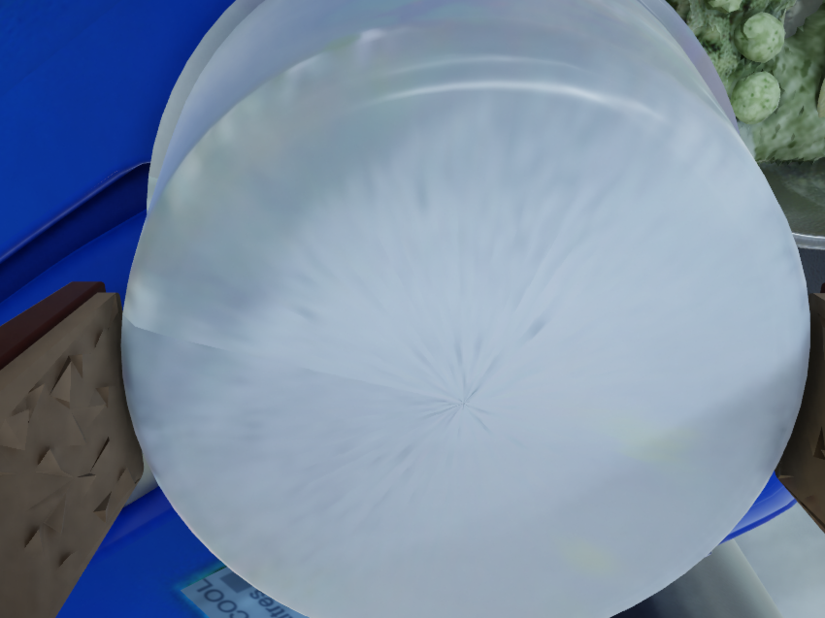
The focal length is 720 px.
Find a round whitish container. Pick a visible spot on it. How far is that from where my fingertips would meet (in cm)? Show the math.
Where the fingertips would meet: at (461, 385), depth ≈ 8.0 cm
Round whitish container: at (447, 325), depth ≈ 6.9 cm
Ahead = object depth - fingertip depth = 6.9 - 8.0 = -1.1 cm
Right of the fingertips ≈ -0.2 cm
Down from the fingertips ≈ -0.7 cm
Distance = sqrt(ahead^2 + right^2 + down^2) = sqrt((-1.1)^2 + (-0.2)^2 + (-0.7)^2) = 1.3 cm
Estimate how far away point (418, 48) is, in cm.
6.2
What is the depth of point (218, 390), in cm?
7.2
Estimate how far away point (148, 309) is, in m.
0.069
